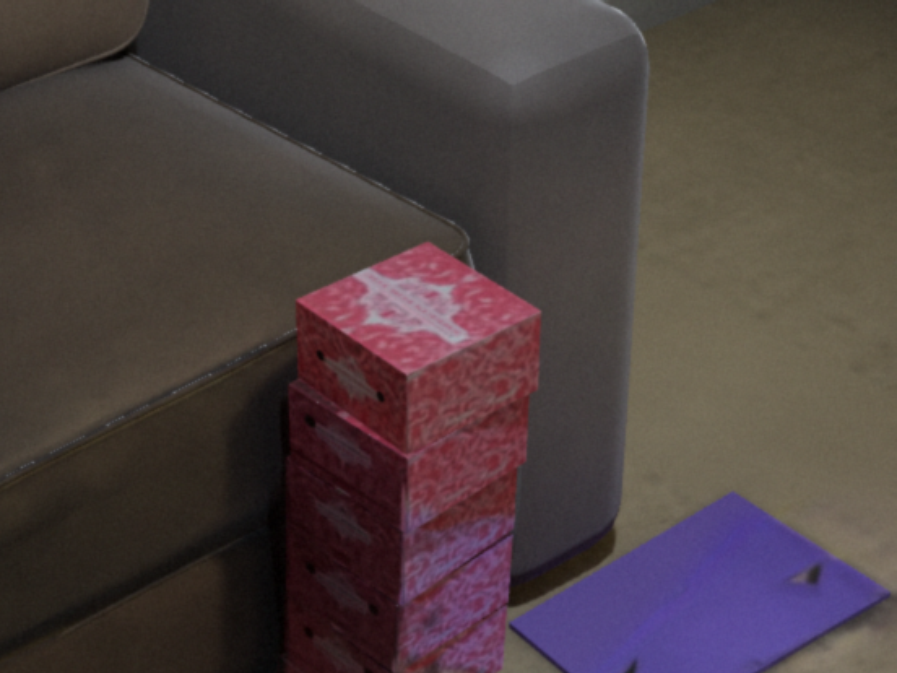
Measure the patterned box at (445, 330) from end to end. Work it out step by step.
Real size ≈ 17.8 cm
Endpoints: (320, 392), (517, 295)
Size in the image = √((517 − 320)² + (392 − 295)²) = 220 px
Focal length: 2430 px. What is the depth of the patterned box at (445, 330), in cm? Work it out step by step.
Distance = focal length × real size ÷ size in the image = 2430 × 17.8 ÷ 220 = 196.6 cm
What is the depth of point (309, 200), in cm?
221.0
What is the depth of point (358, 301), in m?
1.96
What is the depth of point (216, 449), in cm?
203.8
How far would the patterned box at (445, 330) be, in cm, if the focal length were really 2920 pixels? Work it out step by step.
Distance = focal length × real size ÷ size in the image = 2920 × 17.8 ÷ 220 = 236.3 cm
